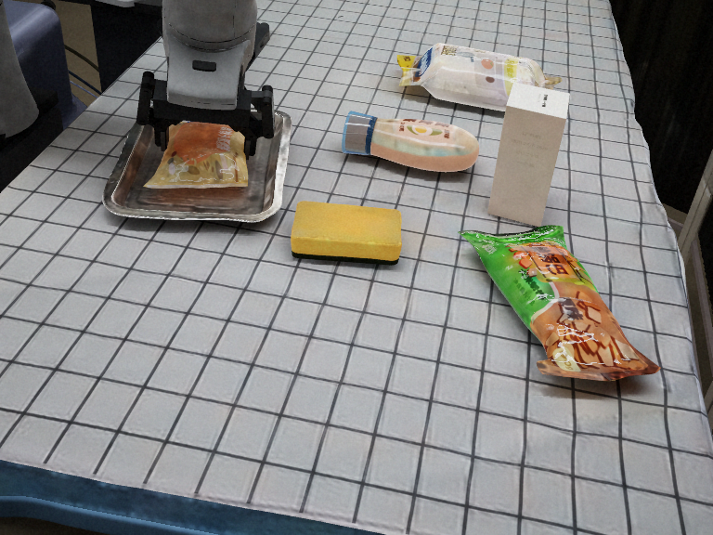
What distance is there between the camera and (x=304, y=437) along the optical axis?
63.3cm

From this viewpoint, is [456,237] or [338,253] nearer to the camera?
[338,253]

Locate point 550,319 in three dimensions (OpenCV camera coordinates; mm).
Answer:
(171, 45, 718)

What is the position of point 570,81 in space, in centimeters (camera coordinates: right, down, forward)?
(31.8, -27.7, 121.1)

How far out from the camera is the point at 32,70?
1178mm

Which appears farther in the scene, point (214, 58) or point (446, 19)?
point (446, 19)

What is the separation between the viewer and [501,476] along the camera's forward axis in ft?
2.024

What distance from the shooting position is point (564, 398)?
0.686 m

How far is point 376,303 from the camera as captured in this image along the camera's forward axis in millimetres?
769

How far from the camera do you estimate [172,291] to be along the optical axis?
30.04 inches

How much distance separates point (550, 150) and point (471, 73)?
0.283 meters

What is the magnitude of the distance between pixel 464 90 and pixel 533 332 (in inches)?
18.10

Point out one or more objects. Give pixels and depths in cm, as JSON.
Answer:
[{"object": "white plastic package", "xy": [477, 67], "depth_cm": 108.4}, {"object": "yellow sponge", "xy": [348, 244], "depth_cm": 79.6}, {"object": "white carton box", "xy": [522, 134], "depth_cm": 83.9}, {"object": "mayonnaise bottle", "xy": [459, 146], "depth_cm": 93.5}]

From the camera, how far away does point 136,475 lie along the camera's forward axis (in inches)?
23.41

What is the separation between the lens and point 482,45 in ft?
4.257

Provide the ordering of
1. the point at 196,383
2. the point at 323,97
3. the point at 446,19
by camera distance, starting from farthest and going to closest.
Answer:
the point at 446,19
the point at 323,97
the point at 196,383

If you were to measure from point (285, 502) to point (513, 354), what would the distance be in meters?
0.255

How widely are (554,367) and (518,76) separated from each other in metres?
0.516
